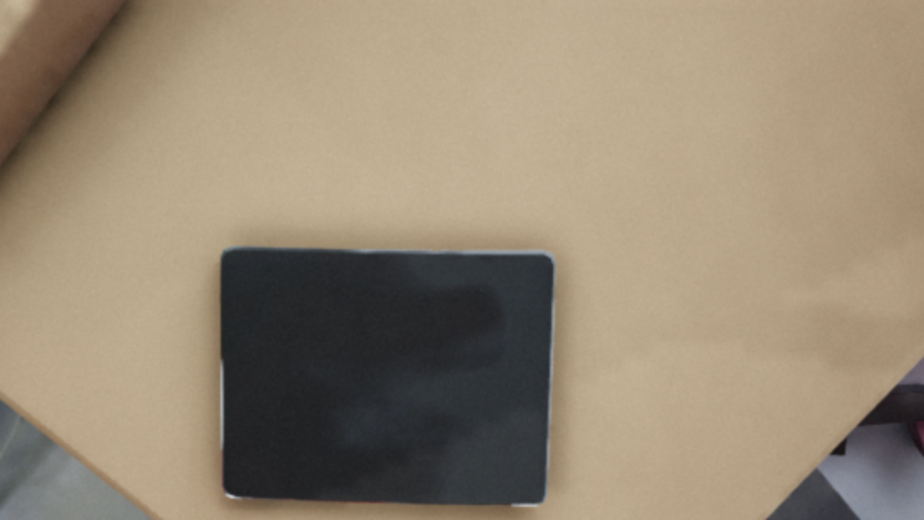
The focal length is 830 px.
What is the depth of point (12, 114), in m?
0.164
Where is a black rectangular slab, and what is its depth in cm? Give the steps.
Position in the image: (338, 422)
Endpoints: (220, 373), (551, 379)
Size in the image = √((551 - 220)² + (379 - 373)²) = 331 px
Actual size ≈ 7.2 cm
Depth = focal length × actual size / size in the image = 830 × 7.2 / 331 = 18.1 cm
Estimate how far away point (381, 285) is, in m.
0.176
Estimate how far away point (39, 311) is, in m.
0.182
